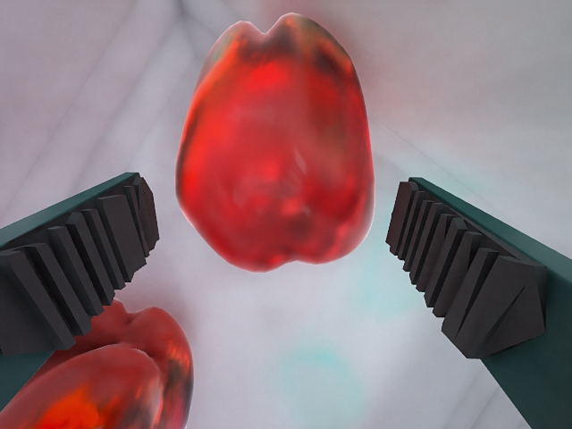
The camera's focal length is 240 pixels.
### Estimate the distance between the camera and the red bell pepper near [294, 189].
0.067m

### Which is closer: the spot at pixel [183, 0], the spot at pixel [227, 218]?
The spot at pixel [227, 218]

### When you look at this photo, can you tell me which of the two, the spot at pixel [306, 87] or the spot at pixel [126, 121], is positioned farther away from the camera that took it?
The spot at pixel [126, 121]

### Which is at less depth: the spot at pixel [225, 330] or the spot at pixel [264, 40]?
The spot at pixel [264, 40]

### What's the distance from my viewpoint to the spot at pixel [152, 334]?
0.100m

